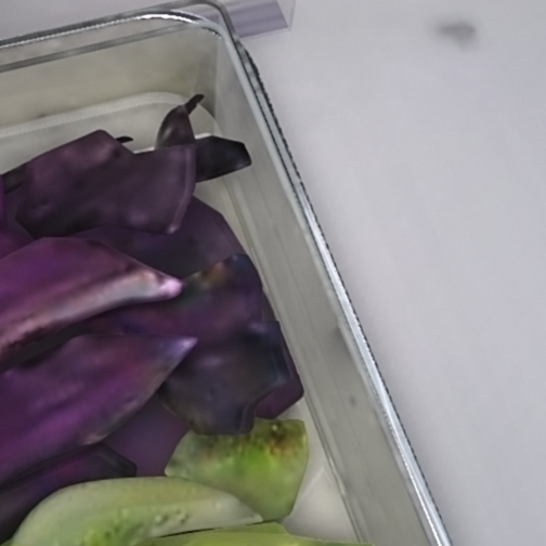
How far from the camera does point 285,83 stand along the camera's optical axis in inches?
8.30

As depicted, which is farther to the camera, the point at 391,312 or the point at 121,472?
the point at 391,312

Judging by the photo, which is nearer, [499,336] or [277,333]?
[277,333]

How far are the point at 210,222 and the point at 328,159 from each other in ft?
0.16

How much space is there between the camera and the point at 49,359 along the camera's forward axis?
14.4 centimetres

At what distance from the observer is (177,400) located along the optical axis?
144mm

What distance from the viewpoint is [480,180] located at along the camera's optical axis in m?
0.20

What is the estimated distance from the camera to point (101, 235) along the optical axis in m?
0.17

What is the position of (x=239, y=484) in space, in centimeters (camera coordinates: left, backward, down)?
(0.8, -14.9, 5.0)

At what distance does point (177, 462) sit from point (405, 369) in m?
0.07

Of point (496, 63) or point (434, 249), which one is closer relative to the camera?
point (434, 249)

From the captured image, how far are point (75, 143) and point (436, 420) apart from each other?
0.12 metres

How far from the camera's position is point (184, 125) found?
6.59 inches

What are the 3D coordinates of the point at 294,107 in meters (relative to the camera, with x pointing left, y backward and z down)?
(-0.007, -0.207, -0.054)

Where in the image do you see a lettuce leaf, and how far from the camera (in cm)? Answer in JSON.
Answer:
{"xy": [144, 510], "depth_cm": 13.4}

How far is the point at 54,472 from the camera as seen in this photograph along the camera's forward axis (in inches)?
5.53

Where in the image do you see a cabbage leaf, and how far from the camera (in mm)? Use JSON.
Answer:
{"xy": [30, 280], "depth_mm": 148}

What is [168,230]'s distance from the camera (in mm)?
156

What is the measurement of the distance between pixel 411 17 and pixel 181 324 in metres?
0.14
